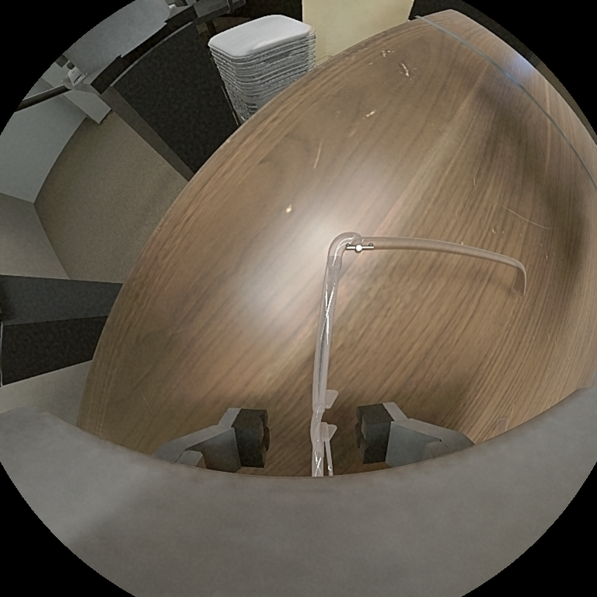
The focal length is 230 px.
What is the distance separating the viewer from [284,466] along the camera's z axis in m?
0.12

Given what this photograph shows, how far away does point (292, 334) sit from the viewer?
0.393 feet

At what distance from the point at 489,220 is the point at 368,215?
0.09 m

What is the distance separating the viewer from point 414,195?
0.383 feet

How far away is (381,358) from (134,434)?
181 millimetres

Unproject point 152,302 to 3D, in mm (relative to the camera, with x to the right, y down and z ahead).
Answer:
(-88, 3, 123)

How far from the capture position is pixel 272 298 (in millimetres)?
120

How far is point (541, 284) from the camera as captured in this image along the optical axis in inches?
4.44

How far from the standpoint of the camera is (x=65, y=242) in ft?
3.43

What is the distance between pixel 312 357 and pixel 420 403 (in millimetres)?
73

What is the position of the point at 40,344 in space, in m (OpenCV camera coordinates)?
(-0.462, 0.083, 0.227)

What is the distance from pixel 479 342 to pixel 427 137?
0.14m

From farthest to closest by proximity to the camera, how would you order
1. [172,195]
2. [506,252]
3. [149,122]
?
1. [172,195]
2. [149,122]
3. [506,252]

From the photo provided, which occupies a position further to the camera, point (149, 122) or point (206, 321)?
point (149, 122)

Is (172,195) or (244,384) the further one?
(172,195)

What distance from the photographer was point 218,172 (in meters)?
0.12

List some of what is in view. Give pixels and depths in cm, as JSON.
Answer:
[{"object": "glasses", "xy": [326, 320], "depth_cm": 7.0}]

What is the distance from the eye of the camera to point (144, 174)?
1.02m
